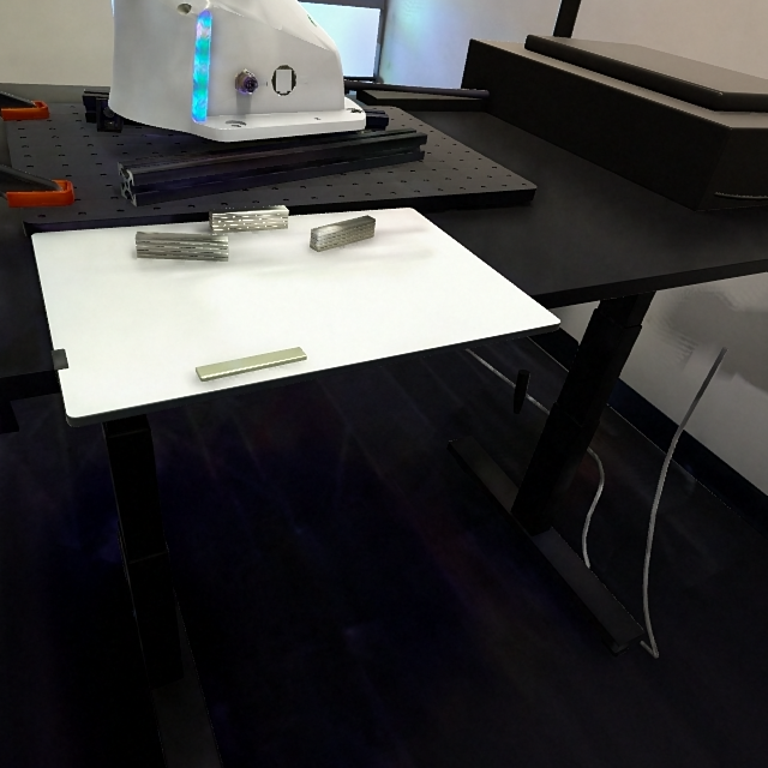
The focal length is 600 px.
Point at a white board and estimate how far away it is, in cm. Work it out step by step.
Pixel: (406, 298)
Edges: (49, 331), (466, 248)
Size in the image = √((466 − 49)² + (331 − 248)²) = 425 px
Real size ≈ 29.9 cm
Distance from the camera = focal length × real size / size in the image = 600 × 29.9 / 425 = 42.2 cm
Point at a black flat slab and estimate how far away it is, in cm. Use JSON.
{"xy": [719, 94], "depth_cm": 66.7}
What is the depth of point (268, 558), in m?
1.278
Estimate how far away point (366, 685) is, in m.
1.091
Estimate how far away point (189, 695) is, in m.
0.964
